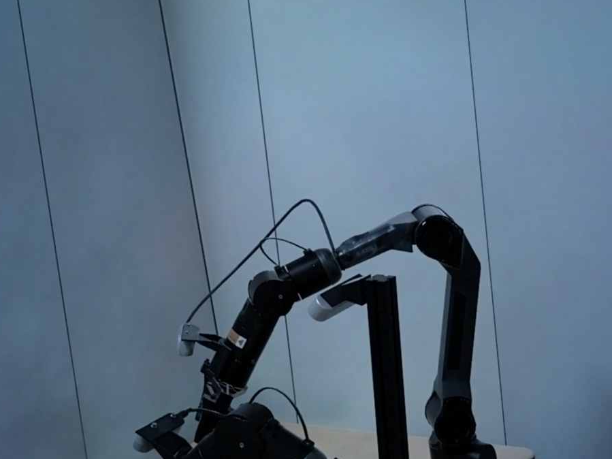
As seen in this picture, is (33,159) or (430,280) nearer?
(33,159)

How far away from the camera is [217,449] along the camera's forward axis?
243.5 cm

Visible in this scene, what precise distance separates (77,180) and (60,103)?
13.0 centimetres

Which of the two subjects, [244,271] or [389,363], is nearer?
[389,363]

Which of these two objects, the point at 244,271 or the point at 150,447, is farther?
the point at 244,271

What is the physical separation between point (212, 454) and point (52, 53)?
0.993 meters

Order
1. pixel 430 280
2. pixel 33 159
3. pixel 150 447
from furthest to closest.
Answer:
1. pixel 430 280
2. pixel 33 159
3. pixel 150 447

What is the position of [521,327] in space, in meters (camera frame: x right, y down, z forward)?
(0.351, 0.159, 3.325)

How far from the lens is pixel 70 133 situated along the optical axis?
10.716 feet

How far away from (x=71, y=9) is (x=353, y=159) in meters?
0.530

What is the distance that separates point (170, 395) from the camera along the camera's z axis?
11.544ft

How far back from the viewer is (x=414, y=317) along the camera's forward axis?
342.3cm

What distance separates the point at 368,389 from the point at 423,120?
0.499m

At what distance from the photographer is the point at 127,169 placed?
341.0 cm

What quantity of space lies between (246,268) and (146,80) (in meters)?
0.379

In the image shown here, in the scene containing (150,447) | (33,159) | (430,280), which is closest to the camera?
(150,447)

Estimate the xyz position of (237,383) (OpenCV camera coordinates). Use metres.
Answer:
(-0.100, 0.222, 2.956)

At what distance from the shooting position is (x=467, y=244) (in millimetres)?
2946

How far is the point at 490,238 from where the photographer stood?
10.855 feet

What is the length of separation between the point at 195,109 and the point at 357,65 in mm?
331

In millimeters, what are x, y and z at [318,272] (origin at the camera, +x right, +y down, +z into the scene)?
(19, 61, 2928)

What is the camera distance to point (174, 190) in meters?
3.531

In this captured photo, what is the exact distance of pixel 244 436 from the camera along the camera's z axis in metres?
2.407
